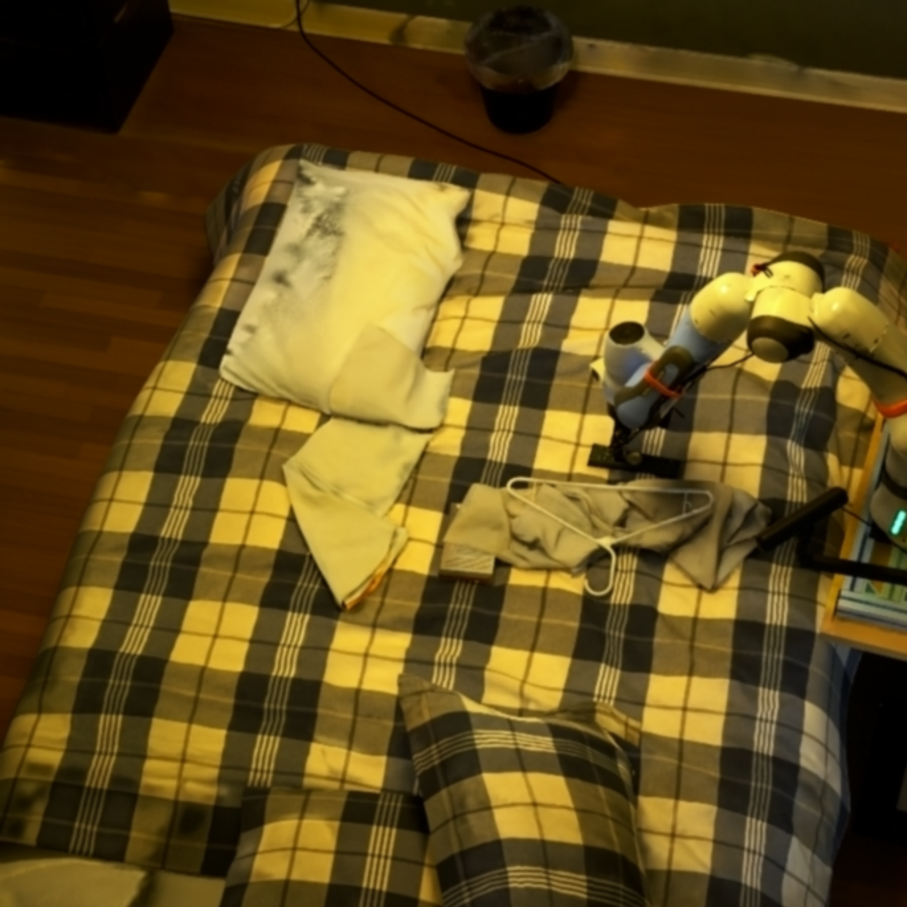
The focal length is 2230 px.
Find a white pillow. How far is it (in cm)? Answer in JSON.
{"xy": [340, 262], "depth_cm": 473.8}
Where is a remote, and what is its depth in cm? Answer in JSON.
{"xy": [597, 456], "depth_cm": 459.9}
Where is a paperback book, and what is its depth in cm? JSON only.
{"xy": [452, 559], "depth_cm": 444.5}
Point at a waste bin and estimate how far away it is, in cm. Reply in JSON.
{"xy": [523, 36], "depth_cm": 606.1}
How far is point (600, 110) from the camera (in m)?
6.136
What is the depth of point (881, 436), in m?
4.466
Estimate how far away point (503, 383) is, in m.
4.736
